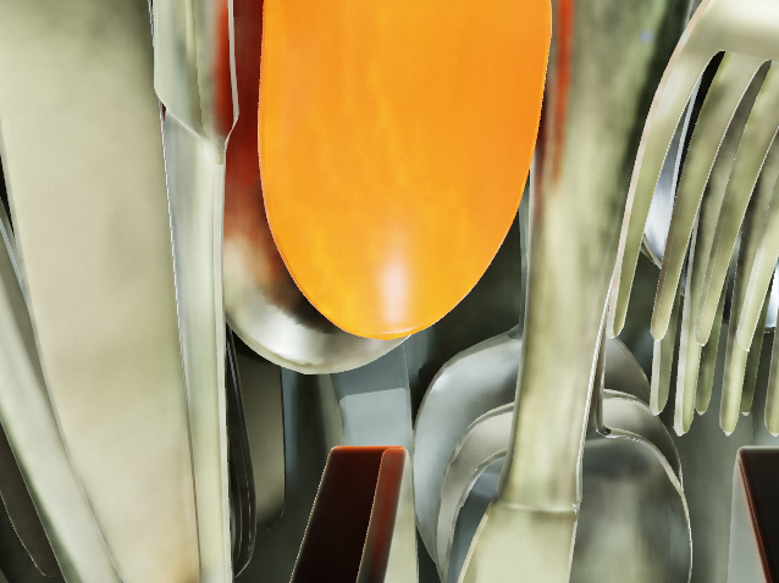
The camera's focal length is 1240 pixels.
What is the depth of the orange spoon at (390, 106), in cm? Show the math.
Real size ≈ 3.2 cm
Endpoints: (259, 100), (540, 114)
Apparent size = √((540 - 259)² + (114 - 100)²) = 281 px
Depth = focal length × real size / apparent size = 1240 × 3.2 / 281 = 14.1 cm
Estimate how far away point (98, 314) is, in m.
0.156
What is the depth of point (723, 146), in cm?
16.0
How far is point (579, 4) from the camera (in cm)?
14.4
